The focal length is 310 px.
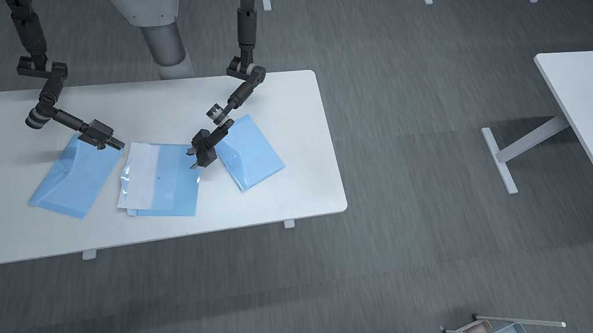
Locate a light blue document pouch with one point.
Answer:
(251, 150)

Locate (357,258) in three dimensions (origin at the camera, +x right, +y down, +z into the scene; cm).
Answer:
(40.4, 61.3, 205.7)

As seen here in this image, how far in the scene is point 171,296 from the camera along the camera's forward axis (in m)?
1.85

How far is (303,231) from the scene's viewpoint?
2.09m

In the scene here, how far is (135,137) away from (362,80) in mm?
1922

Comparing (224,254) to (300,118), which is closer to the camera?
(300,118)

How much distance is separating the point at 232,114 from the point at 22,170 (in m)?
0.91

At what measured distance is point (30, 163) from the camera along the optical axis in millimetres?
1318

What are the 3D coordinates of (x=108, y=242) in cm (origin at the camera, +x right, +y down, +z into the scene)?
(-74.9, 30.3, 122.5)

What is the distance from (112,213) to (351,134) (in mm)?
1726

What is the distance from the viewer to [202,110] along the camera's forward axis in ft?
4.95

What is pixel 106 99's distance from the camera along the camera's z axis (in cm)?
147.9

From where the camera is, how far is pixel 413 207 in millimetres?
2244

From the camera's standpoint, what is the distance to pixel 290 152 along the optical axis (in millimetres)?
1468

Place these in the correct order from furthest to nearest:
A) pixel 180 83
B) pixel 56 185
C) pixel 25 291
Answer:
pixel 25 291, pixel 180 83, pixel 56 185

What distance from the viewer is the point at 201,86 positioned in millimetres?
1565

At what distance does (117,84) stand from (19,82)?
145.7 centimetres
